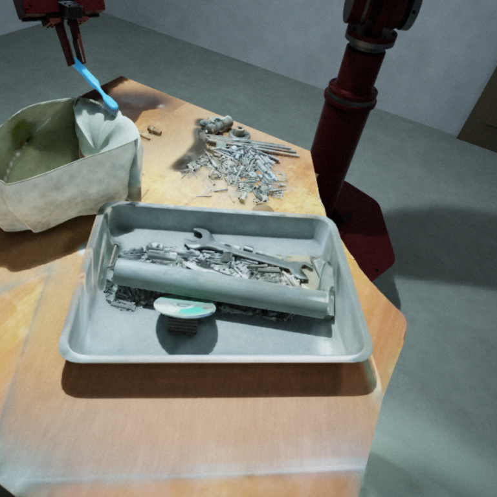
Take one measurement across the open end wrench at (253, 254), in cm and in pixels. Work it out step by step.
Physical size ≈ 17.5 cm
Edge pixels: (199, 239), (301, 268)
Size in the image = √((301 - 199)² + (268 - 239)²) = 106 px
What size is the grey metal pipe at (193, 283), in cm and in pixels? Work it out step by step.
Physical size ≈ 30.9 cm
Edge pixels: (113, 270), (328, 305)
Size in the image = √((328 - 113)² + (305 - 270)²) = 218 px
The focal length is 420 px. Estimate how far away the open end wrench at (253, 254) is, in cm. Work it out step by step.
Depth = focal length × physical size / size in the image = 420 × 17.5 / 106 = 69.3 cm
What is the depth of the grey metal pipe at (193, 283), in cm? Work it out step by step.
Depth = focal length × physical size / size in the image = 420 × 30.9 / 218 = 59.5 cm
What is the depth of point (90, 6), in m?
0.732
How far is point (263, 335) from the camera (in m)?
0.604
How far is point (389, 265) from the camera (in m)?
1.383
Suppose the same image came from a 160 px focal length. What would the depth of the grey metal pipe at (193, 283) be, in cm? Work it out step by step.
Depth = focal length × physical size / size in the image = 160 × 30.9 / 218 = 22.7 cm
